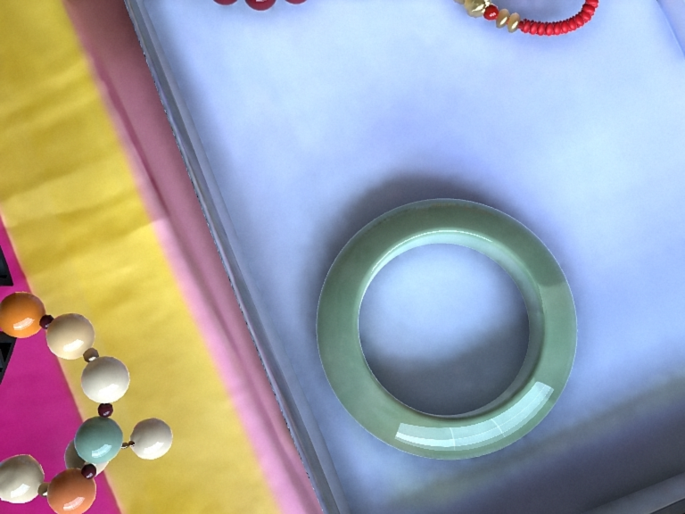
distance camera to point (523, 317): 0.275 m.
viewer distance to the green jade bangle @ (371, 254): 0.259 m.
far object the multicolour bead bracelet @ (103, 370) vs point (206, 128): Point (206, 128).
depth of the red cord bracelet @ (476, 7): 0.283 m.
